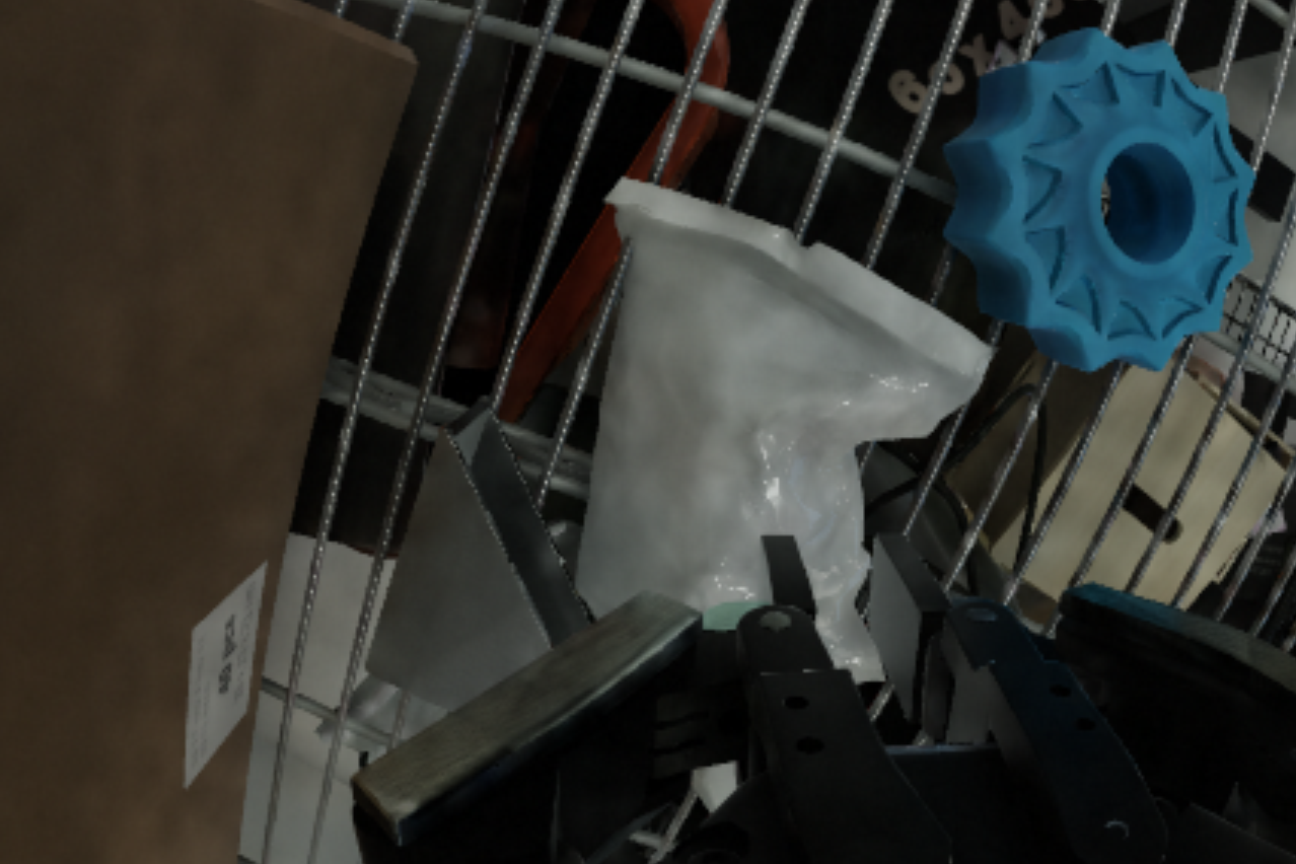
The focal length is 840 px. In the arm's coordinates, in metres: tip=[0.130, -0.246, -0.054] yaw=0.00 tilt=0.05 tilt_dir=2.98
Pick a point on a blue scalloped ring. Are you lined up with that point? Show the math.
Blue scalloped ring: pixel (1014, 165)
Spot straight below the gripper: (812, 515)
Error right in the image ≈ 0.043 m
Error up in the image ≈ 0.084 m
Image right, in the arm's axes = (cos(yaw), sin(yaw)) = (cos(0.00), sin(0.00)) = (1.000, 0.000)
Image up, in the arm's axes = (-sin(yaw), cos(yaw)) = (0.000, 1.000)
Move = error right × image right + error up × image up = 0.043 × (1.000, 0.000) + 0.084 × (0.000, 1.000) = (0.043, 0.084) m
New position = tip + move = (0.130, -0.246) + (0.043, 0.084) = (0.173, -0.162) m
Distance to move = √(0.043² + 0.084²) = 0.094 m
Lined up (within 0.02 m)? 0.094 ≥ 0.02, so no
